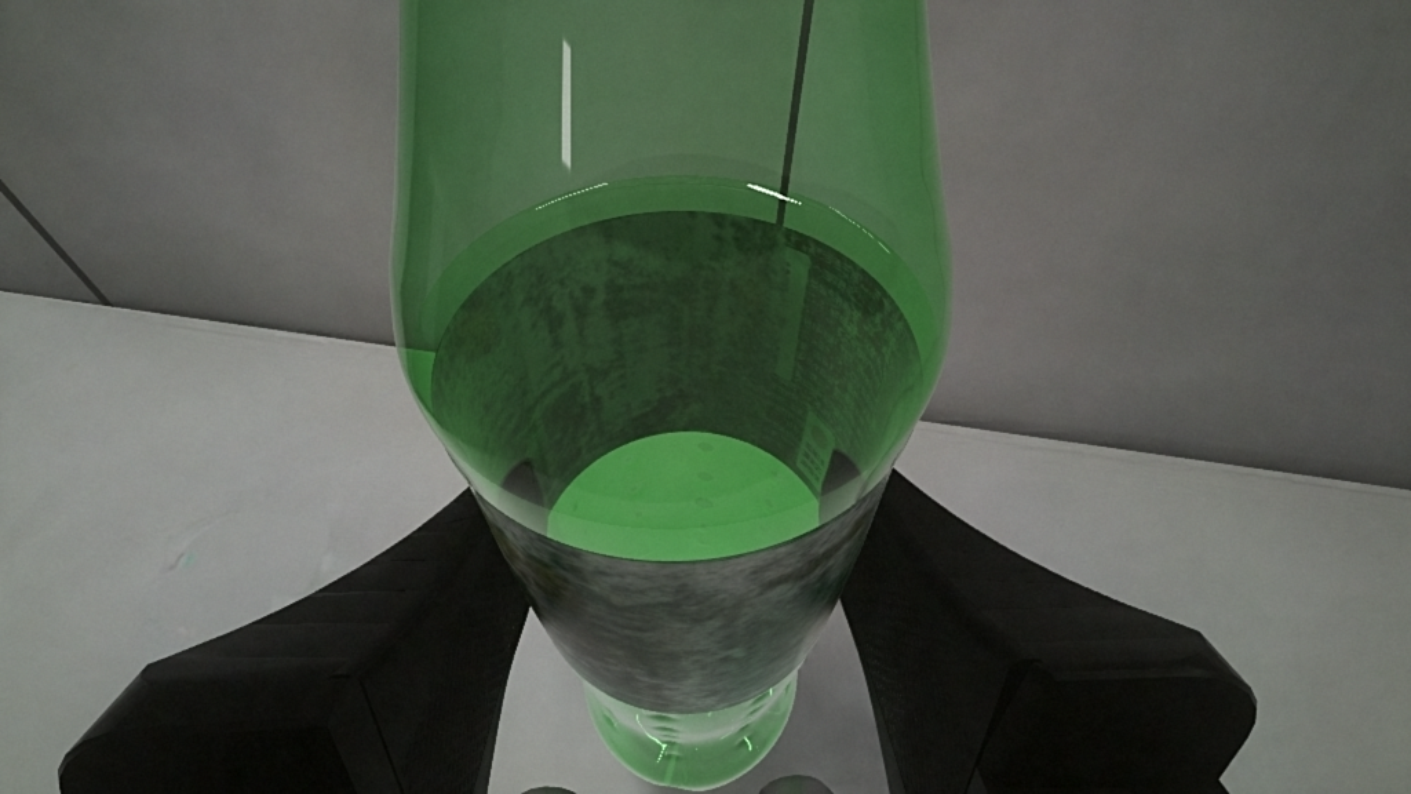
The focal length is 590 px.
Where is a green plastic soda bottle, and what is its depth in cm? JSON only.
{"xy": [740, 235], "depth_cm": 3.9}
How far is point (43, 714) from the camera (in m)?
0.204
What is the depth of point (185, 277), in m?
0.335
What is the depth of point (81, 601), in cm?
23.1
